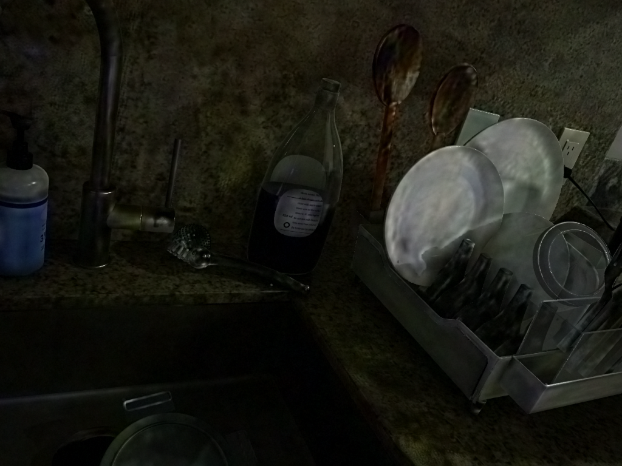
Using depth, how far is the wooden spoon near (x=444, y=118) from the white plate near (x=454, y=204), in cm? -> Around 12.9 cm, point to point.
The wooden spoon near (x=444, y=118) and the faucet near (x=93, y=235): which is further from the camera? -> The wooden spoon is the more distant one.
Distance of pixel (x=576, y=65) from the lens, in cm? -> It's about 94.8 cm away.
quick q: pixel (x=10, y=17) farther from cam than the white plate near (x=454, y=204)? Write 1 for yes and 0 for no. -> 0
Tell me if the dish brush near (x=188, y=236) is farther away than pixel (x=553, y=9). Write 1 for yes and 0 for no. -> 0
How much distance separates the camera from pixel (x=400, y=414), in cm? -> The depth is 59.8 cm.
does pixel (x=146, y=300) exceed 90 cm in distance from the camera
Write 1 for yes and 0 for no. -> 0
